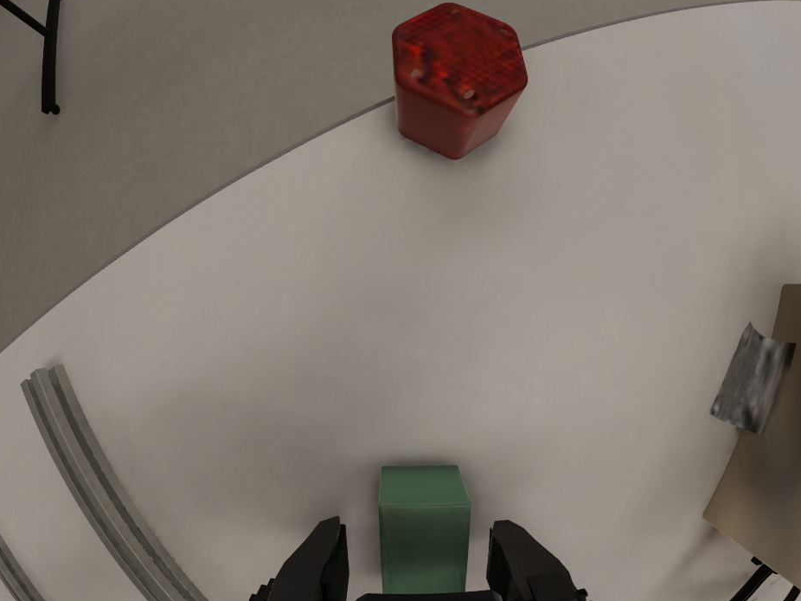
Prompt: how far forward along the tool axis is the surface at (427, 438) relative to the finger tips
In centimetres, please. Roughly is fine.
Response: 2 cm

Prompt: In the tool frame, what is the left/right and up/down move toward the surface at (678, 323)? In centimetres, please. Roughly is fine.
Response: 11 cm right and 8 cm up

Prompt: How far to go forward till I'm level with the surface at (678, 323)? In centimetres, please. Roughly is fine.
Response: 2 cm

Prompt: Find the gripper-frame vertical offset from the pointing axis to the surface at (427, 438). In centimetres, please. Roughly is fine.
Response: 4 cm up

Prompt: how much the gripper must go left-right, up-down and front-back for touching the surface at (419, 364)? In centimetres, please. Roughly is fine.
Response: 0 cm right, 7 cm up and 2 cm forward

